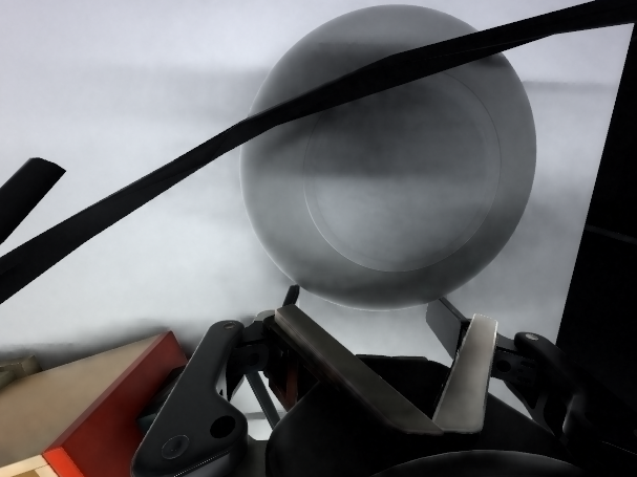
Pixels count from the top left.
I'm wondering how far point (548, 310) is from point (344, 194).
A) 30.4 centimetres
B) 20.4 centimetres
C) 13.7 centimetres
D) 9.2 centimetres
Answer: B
What's the distance to point (112, 428) from the camera position?
A) 1.8 centimetres
B) 3.5 centimetres
C) 13.2 centimetres
D) 6.8 centimetres
Answer: C
How long would a straight line from point (633, 64) to point (100, 25) be?
A) 266.3 centimetres
B) 498.3 centimetres
C) 142.4 centimetres
D) 932.4 centimetres
Answer: C
Could you figure out which of point (94, 108) and point (326, 385) is farther away?
A) point (326, 385)
B) point (94, 108)
Answer: B
Find the distance between point (633, 64) and the camera.
A) 74.8 centimetres
B) 153.2 centimetres
C) 36.5 centimetres
Answer: A
Going by depth from the camera, is point (344, 194) the nearer one relative to point (100, 25)?
A) Yes
B) No
Answer: A
Tell me the distance between point (326, 385) and point (112, 428).
A) 13.2 centimetres
B) 45.3 centimetres
C) 24.5 centimetres
Answer: A
What's the camera depth reading for point (548, 310)?
A) 17.8 centimetres
B) 10.0 centimetres
Answer: A
